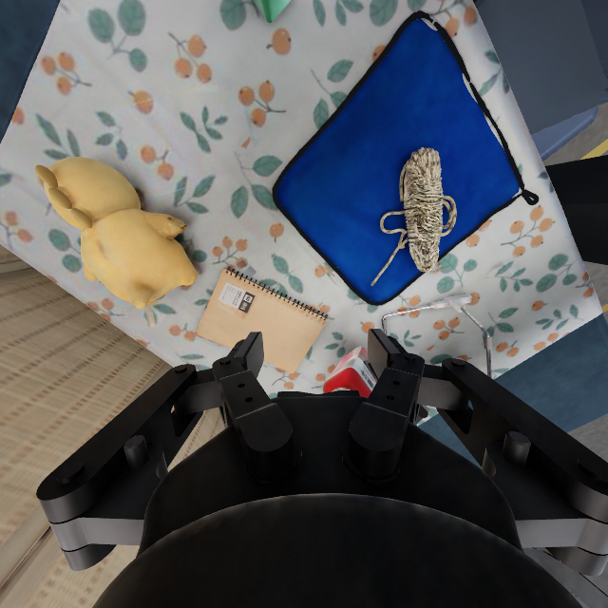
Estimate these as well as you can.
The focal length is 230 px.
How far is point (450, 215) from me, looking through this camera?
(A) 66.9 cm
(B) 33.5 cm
(B) 33.5 cm
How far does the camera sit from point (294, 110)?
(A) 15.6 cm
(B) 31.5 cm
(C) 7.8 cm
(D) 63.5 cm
(B) 31.5 cm
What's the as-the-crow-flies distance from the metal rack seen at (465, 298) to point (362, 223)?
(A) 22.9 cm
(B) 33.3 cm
(A) 22.9 cm
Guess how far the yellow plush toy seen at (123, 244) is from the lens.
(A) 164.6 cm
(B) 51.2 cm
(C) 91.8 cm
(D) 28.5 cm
(D) 28.5 cm
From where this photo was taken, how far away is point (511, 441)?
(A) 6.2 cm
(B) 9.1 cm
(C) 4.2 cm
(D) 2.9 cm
(A) 6.2 cm
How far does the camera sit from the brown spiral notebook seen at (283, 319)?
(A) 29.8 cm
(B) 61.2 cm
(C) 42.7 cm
(C) 42.7 cm
